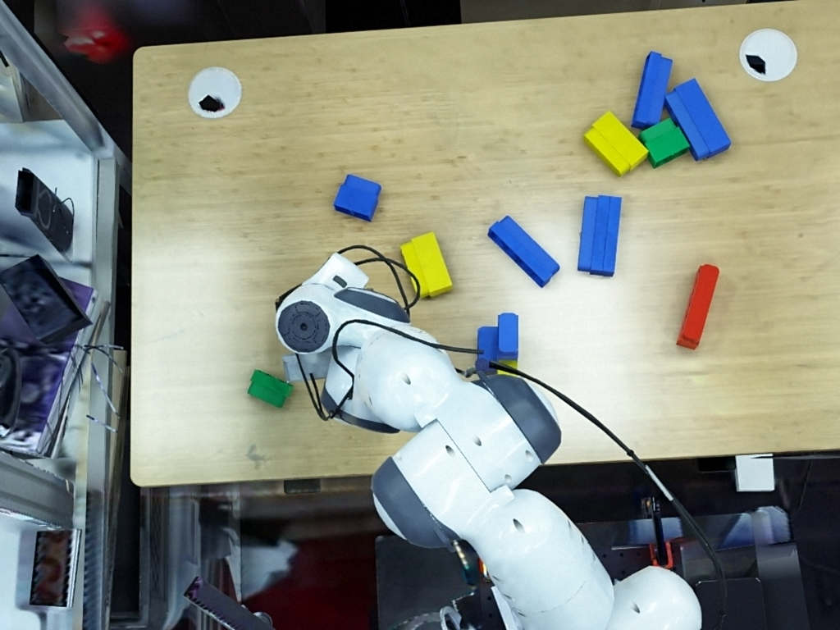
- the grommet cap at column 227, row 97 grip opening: 0.09 meters.
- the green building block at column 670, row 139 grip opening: 0.06 meters.
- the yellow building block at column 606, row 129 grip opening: 0.06 meters.
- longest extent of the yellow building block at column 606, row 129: 0.10 meters.
